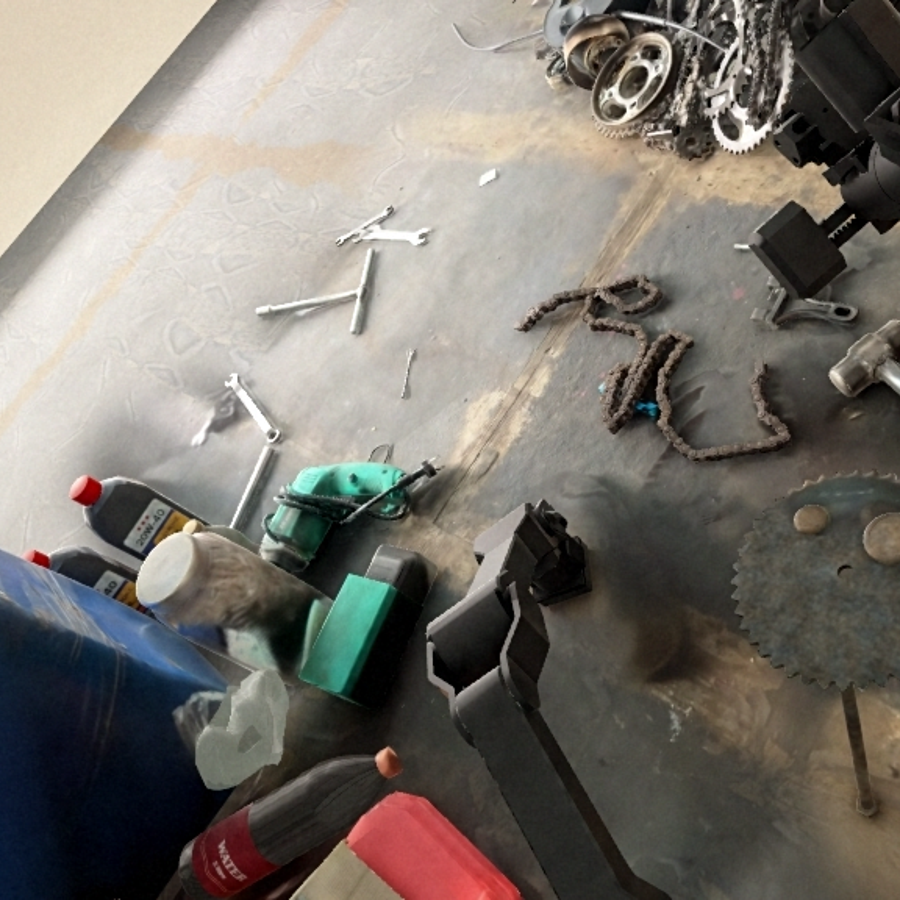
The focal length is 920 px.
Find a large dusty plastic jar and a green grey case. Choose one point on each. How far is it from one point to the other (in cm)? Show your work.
Large dusty plastic jar: at (246, 619), depth ≈ 106.9 cm
Green grey case: at (350, 636), depth ≈ 107.0 cm
Gap across the image ≈ 12.4 cm
Depth gap = 107.0 − 106.9 = 0.1 cm
Distance = √(gap across the image² + depth gap²) = √(12.4² + 0.1²) = 12.4 cm
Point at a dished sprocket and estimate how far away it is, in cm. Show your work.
Location: (669, 72)
Edge pixels: (614, 137), (657, 29)
Size in the image = √((657 − 614)² + (137 − 29)²) = 116 px
Physical size ≈ 17.0 cm
Distance = focal length × physical size ÷ size in the image = 920 × 17.0 ÷ 116 = 134.8 cm
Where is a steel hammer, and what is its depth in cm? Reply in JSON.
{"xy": [878, 357], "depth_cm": 93.7}
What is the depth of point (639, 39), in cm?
142.6
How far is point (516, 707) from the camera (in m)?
0.584
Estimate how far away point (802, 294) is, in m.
0.649
